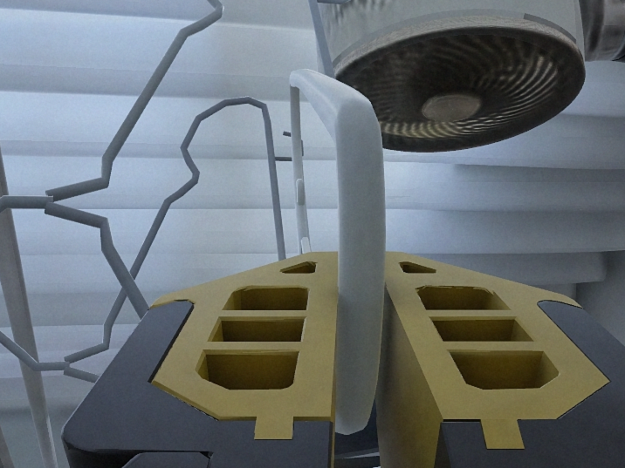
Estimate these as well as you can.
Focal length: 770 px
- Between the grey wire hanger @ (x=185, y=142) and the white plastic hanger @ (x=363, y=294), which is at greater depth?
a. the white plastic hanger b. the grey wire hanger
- b. the grey wire hanger
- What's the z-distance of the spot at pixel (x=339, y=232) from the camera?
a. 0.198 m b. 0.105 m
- b. 0.105 m
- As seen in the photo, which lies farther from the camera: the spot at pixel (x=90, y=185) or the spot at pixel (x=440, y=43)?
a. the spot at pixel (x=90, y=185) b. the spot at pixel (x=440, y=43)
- b. the spot at pixel (x=440, y=43)
